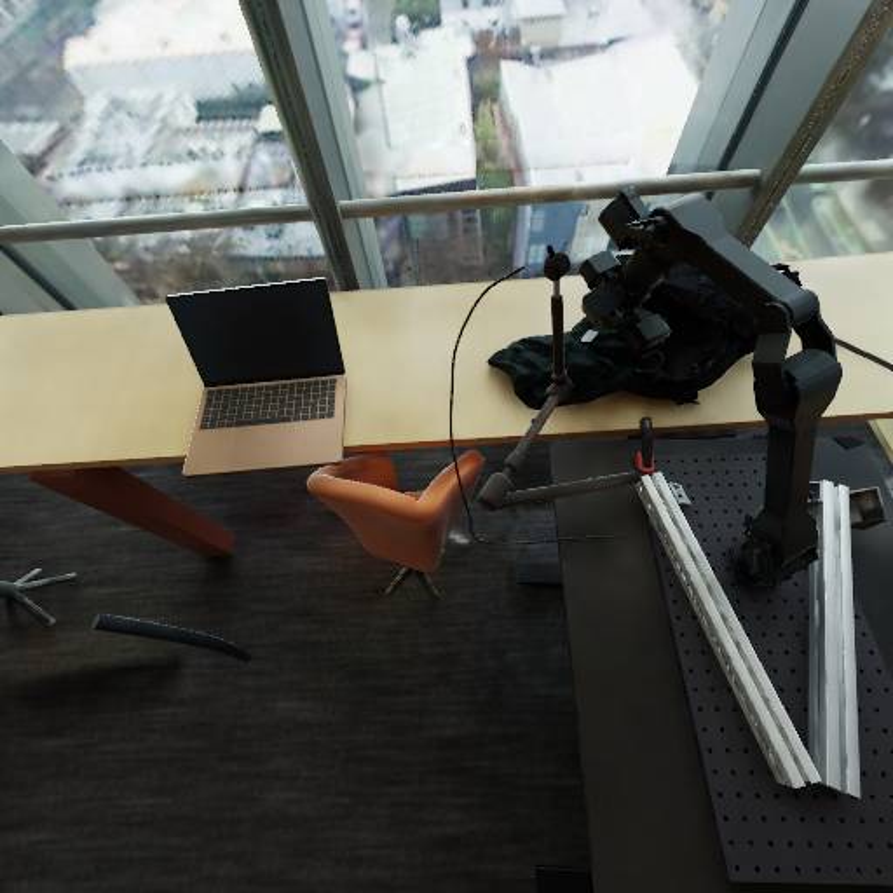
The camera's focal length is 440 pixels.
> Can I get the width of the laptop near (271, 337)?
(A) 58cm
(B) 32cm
B
